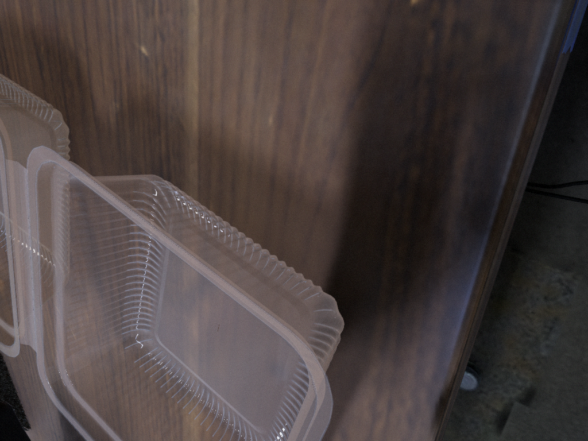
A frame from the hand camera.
Of the spot at pixel (271,26) and the spot at pixel (103,83), is the latter farther from the camera?
Answer:
yes
Identify the one closer to the camera: the spot at pixel (197,195) or the spot at pixel (305,15).
Answer:
spot at pixel (305,15)
I'd like to know the distance between the spot at pixel (287,94) and the spot at pixel (271,26). I need it in cm. Just the number.
Answer:
2.0
Can you tell how far the spot at pixel (305,57) is from the camera? I need it in cm. Just the number.
Answer:
14.3
